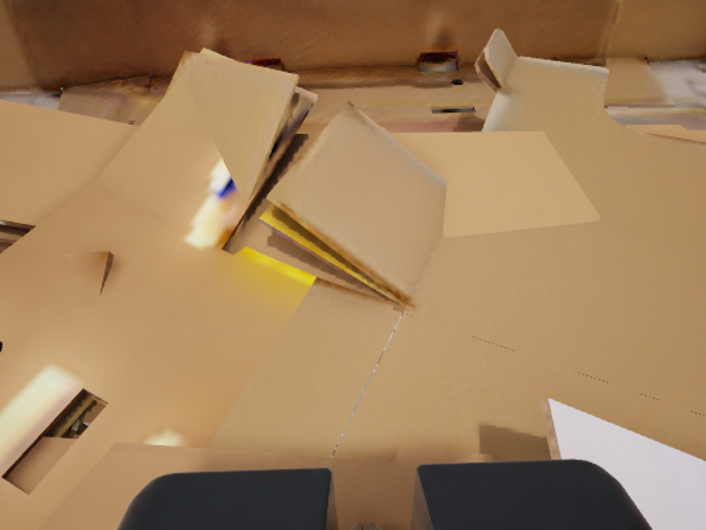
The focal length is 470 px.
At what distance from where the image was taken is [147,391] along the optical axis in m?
0.186

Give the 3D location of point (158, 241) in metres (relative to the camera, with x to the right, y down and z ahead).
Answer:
(-0.097, -0.012, 0.233)

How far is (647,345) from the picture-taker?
19.6 centimetres

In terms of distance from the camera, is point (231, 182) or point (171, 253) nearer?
point (171, 253)

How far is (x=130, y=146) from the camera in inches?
10.18

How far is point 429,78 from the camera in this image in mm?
452

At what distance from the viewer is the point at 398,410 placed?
0.181m

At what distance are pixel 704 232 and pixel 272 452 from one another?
0.229m

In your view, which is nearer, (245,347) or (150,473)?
(150,473)

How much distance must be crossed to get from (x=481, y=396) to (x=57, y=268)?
0.196 metres

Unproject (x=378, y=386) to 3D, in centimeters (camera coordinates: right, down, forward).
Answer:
(1.0, 4.8, 18.8)

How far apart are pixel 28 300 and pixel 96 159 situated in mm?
95

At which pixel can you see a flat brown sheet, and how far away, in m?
(198,313), 0.211 m

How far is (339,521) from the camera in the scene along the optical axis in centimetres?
15.3

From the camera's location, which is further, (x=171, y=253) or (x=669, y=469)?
(x=171, y=253)

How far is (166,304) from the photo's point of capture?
0.212 m

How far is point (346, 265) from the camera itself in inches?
8.68

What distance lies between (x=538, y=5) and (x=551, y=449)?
0.448 m
